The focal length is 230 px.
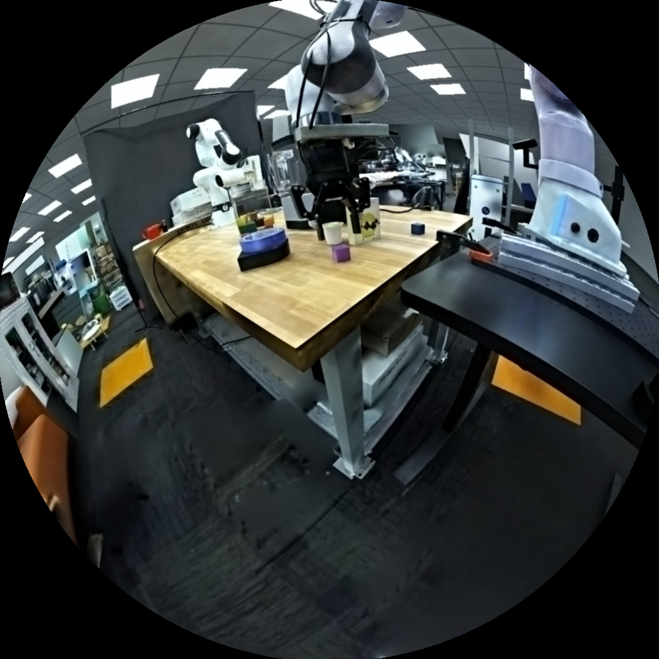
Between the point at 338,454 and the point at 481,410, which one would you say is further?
the point at 481,410

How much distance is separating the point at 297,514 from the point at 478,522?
25.91 inches

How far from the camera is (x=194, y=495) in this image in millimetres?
673

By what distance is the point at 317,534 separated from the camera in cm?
56.4

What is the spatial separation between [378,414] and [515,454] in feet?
2.130

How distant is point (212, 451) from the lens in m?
0.853

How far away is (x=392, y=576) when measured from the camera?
40.3 centimetres

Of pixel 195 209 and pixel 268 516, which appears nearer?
pixel 268 516

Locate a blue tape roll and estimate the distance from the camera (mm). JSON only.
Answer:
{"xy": [277, 235], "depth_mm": 433}

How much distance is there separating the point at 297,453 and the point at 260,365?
1.529ft

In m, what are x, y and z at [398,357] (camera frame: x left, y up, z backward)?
(-0.264, -0.107, -0.844)

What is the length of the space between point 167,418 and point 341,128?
1444mm

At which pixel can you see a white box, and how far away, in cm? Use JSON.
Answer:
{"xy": [375, 364], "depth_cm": 81.7}

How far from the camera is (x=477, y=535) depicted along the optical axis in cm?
43.8

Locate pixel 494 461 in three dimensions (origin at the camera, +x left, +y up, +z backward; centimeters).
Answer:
(-66.2, -52.8, -64.4)

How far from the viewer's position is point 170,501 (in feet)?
2.075

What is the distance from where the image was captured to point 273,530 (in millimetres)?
578

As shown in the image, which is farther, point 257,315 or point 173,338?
point 173,338

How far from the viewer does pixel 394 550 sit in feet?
1.578
